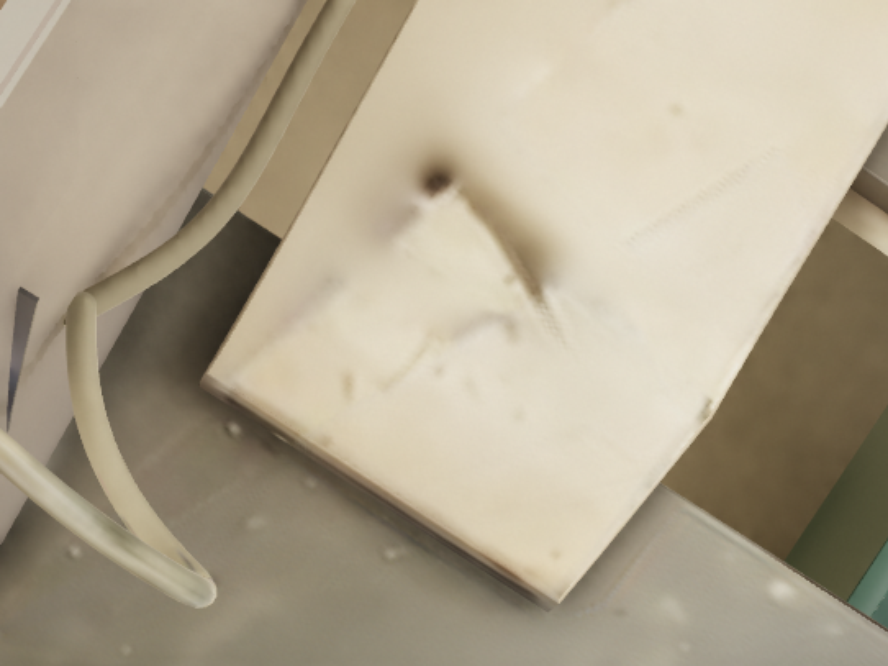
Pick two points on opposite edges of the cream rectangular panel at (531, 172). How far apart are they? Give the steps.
Actual size ~ 11.7 cm
Edge pixels: (372, 77), (771, 316)
Size in pixels = sqrt((771 - 372)**2 + (316 - 77)**2) = 465 px
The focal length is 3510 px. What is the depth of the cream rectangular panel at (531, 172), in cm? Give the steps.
Depth = focal length * actual size / size in pixels = 3510 * 11.7 / 465 = 88.3 cm
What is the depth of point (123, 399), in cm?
86.6
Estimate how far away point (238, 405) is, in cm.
86.5
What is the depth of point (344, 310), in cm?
86.6
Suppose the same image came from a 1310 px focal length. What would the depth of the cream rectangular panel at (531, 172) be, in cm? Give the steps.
Depth = focal length * actual size / size in pixels = 1310 * 11.7 / 465 = 33.0 cm
